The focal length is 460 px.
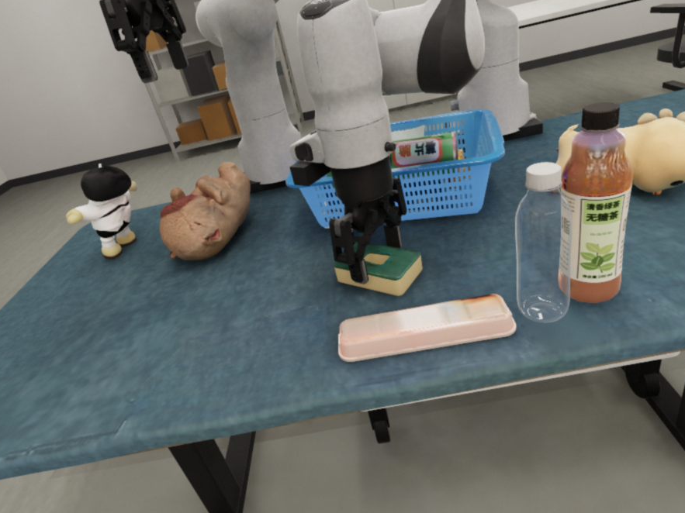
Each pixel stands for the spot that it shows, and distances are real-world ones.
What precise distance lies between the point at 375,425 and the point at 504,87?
88.4 cm

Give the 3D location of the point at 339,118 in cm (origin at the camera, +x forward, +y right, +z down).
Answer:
(50.2, -0.4, -15.2)

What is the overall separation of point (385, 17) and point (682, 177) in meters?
0.466

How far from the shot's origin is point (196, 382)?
53.9 cm

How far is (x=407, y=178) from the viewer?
70.9cm

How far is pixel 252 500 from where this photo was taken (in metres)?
1.207

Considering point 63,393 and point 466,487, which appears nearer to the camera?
point 63,393

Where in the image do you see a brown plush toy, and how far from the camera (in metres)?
(216,211), 0.773 metres

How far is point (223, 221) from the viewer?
0.782m

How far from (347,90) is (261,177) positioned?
0.563m

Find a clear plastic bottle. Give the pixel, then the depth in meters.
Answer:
(554, 227), 0.437 meters

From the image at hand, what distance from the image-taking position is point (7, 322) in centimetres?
75.9

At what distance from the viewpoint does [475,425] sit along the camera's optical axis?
1.263 metres

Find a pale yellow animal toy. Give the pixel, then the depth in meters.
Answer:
(655,159), 0.636 meters

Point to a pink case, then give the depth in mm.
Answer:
[374,328], 518 mm

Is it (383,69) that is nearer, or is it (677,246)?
(383,69)

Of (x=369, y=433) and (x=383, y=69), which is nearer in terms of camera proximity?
(x=383, y=69)

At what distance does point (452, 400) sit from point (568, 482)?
0.353m

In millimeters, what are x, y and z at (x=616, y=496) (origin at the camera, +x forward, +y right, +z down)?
(1039, 617, 541)

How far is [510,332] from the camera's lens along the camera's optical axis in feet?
1.633

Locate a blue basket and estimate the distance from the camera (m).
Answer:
(487,143), 0.754 m

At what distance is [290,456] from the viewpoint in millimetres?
1300
